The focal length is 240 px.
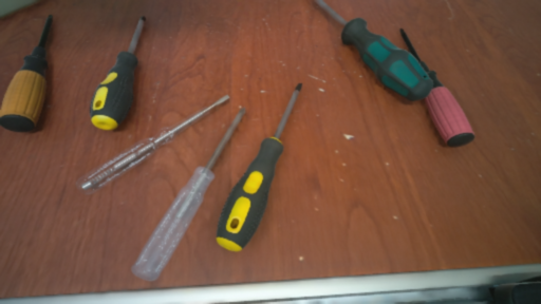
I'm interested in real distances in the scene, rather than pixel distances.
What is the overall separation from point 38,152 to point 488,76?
424 mm

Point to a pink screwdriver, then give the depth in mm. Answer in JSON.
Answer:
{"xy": [448, 117], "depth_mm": 194}

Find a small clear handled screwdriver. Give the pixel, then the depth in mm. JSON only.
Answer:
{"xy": [112, 165], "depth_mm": 167}

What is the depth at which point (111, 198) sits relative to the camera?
17.1cm

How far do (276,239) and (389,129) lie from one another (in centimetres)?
13.8

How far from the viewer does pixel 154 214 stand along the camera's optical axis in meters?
0.167

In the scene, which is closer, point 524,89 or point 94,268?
point 94,268

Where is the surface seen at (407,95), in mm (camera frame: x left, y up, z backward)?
(-122, 50, -211)

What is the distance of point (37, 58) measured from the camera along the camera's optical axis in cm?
21.5

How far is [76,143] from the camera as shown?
0.191 metres

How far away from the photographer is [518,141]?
209mm

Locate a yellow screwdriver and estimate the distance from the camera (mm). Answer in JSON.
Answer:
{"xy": [19, 100], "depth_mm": 182}

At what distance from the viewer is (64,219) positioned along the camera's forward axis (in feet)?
0.533

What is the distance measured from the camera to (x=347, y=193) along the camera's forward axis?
180mm

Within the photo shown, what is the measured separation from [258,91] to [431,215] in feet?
0.575

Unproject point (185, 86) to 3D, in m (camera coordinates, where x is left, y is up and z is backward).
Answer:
(0.081, 0.063, -0.225)

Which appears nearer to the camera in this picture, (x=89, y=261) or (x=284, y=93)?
(x=89, y=261)

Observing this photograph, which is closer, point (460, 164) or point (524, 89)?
point (460, 164)

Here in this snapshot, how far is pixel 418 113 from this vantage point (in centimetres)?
22.0

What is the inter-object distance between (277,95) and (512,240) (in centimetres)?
21.0
